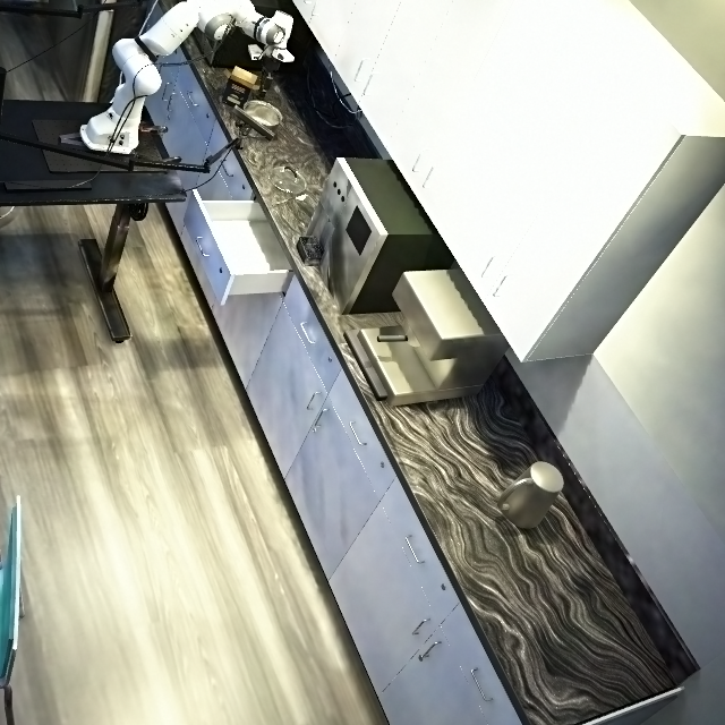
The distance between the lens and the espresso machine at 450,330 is 3.29 m.
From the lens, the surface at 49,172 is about 3.66 m away.
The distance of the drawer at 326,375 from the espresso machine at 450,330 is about 0.61 m.
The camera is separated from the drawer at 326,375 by 3.69 m.
